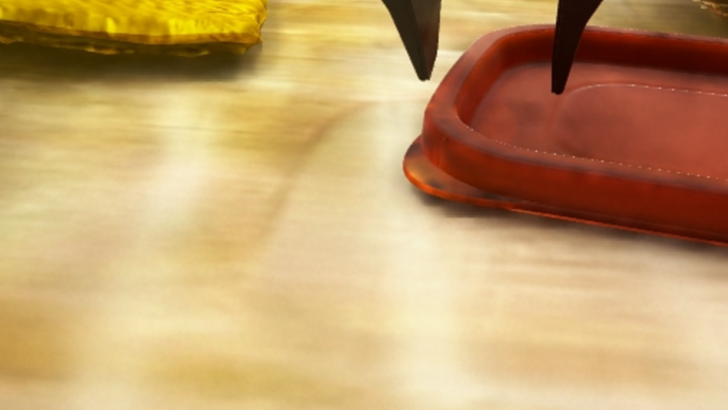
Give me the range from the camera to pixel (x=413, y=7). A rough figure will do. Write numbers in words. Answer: eight inches
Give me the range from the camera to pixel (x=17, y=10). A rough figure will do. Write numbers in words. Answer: ten inches
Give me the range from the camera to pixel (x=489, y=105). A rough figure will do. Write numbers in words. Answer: nine inches
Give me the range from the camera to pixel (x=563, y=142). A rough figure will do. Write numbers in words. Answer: eight inches
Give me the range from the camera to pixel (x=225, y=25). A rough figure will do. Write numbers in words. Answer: ten inches
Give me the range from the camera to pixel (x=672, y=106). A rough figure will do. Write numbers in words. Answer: nine inches
